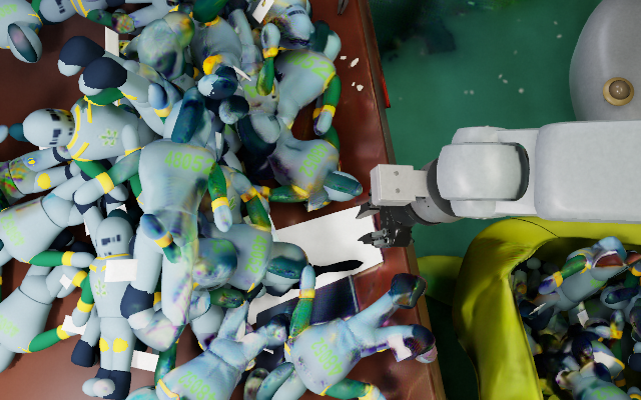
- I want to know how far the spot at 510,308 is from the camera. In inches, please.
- 51.2 in.
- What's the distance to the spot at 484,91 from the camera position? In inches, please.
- 72.0 in.
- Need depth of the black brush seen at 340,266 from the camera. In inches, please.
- 43.3 in.
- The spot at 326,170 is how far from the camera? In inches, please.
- 43.0 in.
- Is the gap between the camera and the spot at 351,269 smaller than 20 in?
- No.
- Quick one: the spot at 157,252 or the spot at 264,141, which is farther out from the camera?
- The spot at 264,141.
